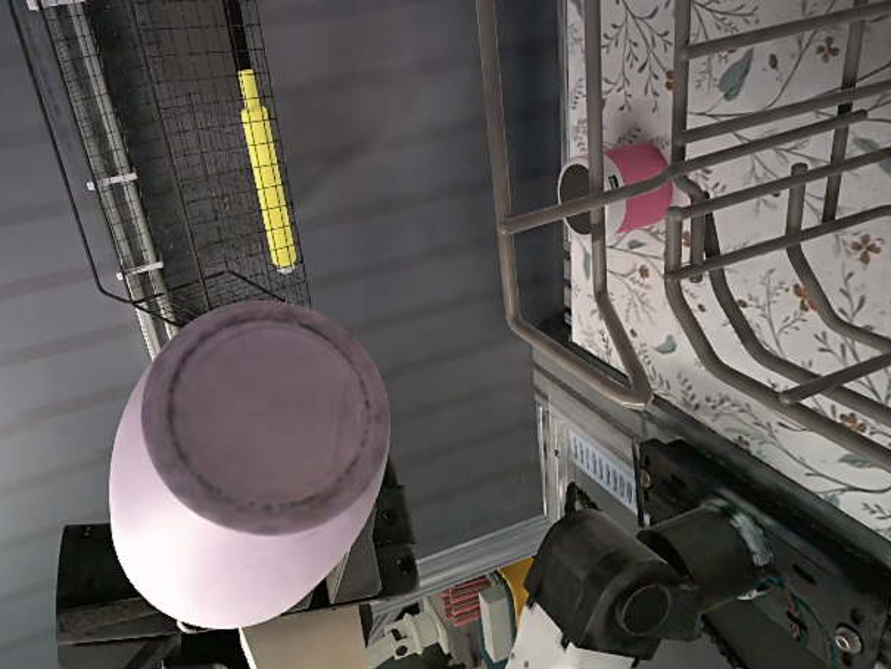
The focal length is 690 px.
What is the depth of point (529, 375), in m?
0.774
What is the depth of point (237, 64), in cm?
42.8
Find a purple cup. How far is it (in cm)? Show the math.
Pixel: (270, 429)
Edges: (126, 405), (364, 524)
Apparent span = √((364 - 126)² + (524 - 405)²) = 266 px
Physical span ≈ 5.9 cm
Distance from the camera = focal length × physical span / apparent span = 690 × 5.9 / 266 = 15.3 cm
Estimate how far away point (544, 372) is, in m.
0.764
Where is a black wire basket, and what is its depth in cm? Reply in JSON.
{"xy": [170, 153], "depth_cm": 39.9}
